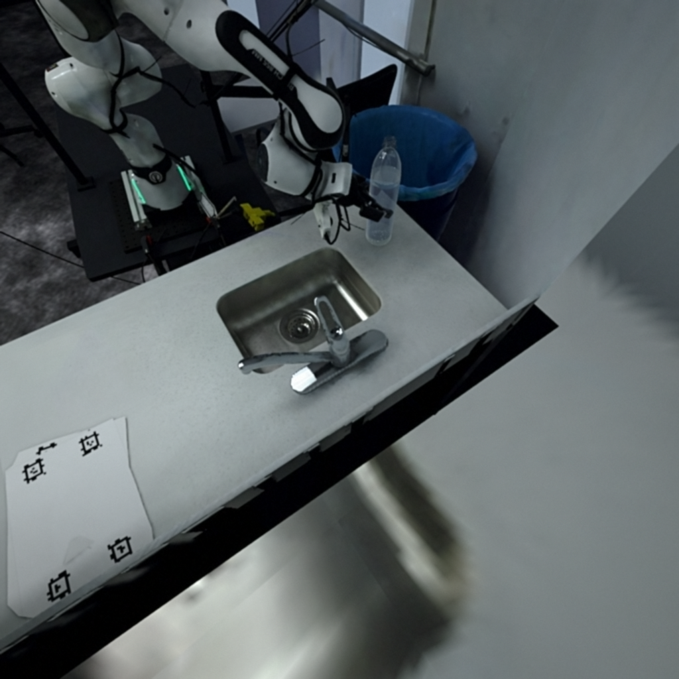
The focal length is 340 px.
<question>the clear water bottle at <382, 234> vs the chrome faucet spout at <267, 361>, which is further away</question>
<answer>I'd go with the clear water bottle.</answer>
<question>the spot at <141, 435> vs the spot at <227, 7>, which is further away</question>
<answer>I'd go with the spot at <141, 435>.</answer>
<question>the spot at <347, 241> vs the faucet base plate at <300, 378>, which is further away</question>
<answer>I'd go with the spot at <347, 241>.</answer>
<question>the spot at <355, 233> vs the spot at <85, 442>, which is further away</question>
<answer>I'd go with the spot at <355, 233>.</answer>
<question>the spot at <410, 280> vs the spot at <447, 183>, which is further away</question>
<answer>I'd go with the spot at <447, 183>.</answer>
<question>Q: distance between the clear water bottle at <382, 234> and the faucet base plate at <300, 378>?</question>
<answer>About 461 mm, straight-line.</answer>
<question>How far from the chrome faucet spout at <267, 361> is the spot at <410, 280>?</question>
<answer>Estimated: 469 mm.</answer>
